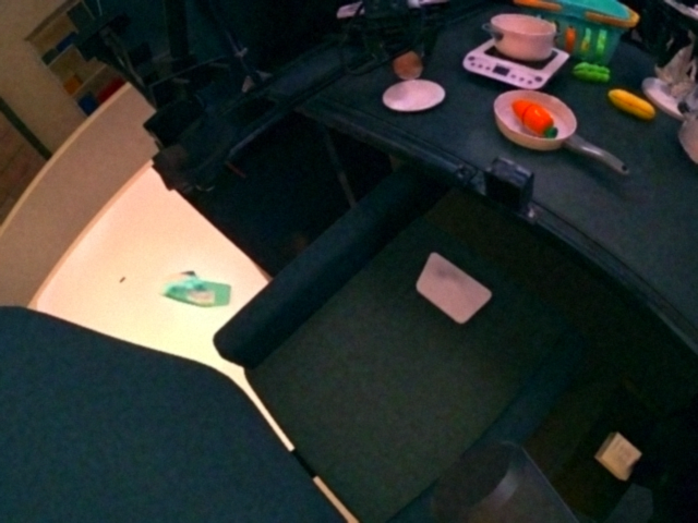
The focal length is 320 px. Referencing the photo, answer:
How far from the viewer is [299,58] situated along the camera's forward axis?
0.638 m

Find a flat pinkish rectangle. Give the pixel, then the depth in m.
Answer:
(456, 301), 0.499 m

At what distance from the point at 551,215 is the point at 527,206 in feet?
0.097

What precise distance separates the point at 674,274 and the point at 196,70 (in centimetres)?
57.4

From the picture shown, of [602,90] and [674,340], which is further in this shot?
[602,90]

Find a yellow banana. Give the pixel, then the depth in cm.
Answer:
(626, 101), 31.8 cm

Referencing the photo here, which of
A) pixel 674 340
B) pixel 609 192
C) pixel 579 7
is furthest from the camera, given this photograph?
pixel 579 7

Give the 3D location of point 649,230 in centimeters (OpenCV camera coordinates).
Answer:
(34.6, -3.6, 24.7)

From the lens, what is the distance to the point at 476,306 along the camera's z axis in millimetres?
485

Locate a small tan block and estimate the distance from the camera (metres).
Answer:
(622,461), 0.331 metres

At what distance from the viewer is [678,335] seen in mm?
188

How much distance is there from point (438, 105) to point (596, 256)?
31.8 centimetres

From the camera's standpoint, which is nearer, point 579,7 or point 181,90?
point 181,90

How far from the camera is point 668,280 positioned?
21.6cm

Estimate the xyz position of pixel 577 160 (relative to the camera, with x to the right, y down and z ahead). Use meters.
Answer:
(0.294, -0.130, 0.320)

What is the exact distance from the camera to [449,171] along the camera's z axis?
363 millimetres

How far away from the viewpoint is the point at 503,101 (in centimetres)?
37.7

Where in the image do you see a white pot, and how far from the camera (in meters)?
[538,35], 0.345 meters

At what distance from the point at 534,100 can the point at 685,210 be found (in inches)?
10.57

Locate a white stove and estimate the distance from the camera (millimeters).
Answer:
(516, 77), 392 millimeters

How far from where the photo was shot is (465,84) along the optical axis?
0.452m

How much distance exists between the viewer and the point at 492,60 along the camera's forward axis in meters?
0.420
